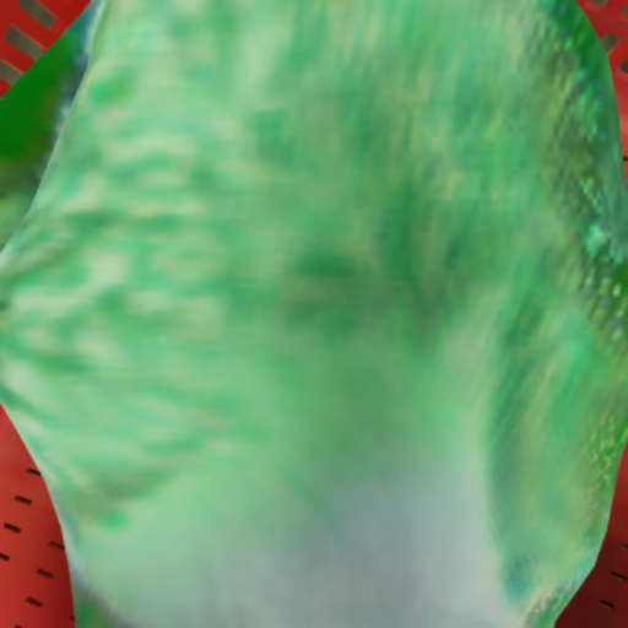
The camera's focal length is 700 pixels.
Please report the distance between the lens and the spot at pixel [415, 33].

about 72 millimetres

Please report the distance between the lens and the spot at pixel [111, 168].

about 81 millimetres

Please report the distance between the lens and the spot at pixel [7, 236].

about 93 millimetres

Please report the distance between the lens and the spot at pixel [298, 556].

about 105 millimetres

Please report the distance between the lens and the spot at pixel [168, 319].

about 84 millimetres

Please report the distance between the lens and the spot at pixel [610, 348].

about 93 millimetres

